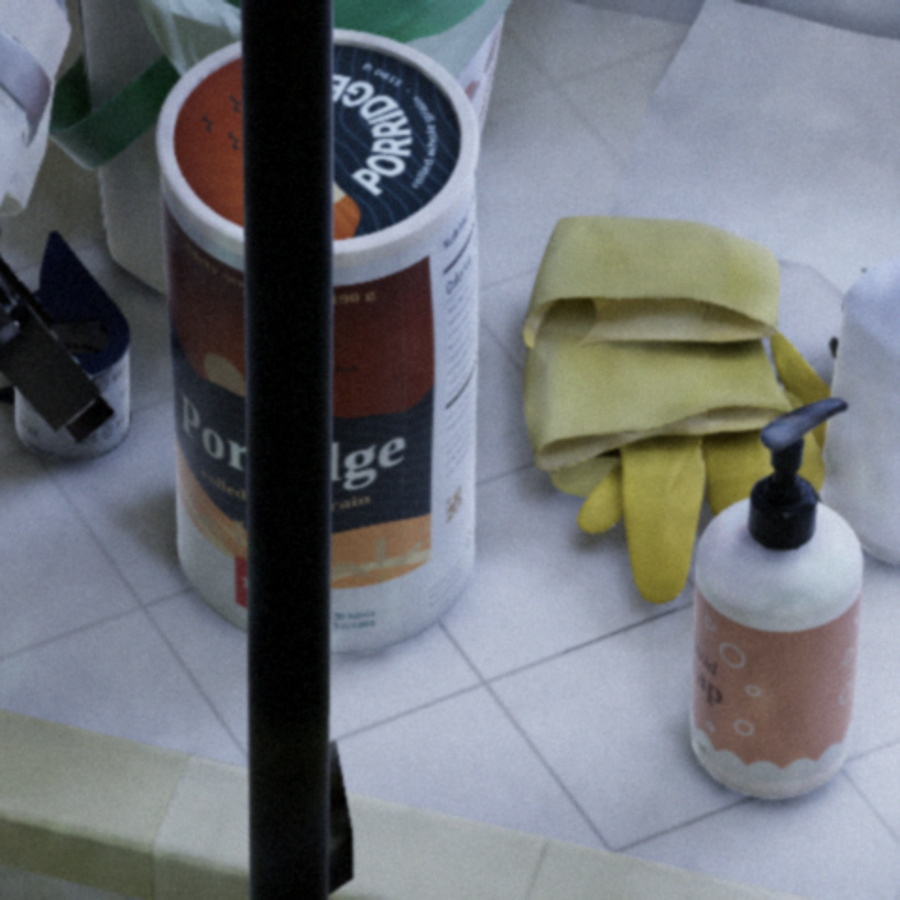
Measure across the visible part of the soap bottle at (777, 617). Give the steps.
Actual size ≈ 6.7 cm
Opposite edges: (693, 614), (860, 620)
Size in pixels = √((860 − 693)² + (620 − 614)²) = 167 px
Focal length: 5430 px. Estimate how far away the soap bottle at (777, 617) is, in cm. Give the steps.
Distance from the camera = focal length × actual size / size in pixels = 5430 × 6.7 / 167 = 217.9 cm
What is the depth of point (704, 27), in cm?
256.2
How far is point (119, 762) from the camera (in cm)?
225.9
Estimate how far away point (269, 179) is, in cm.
143.3
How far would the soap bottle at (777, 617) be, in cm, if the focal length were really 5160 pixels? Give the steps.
Distance from the camera = focal length × actual size / size in pixels = 5160 × 6.7 / 167 = 207.0 cm
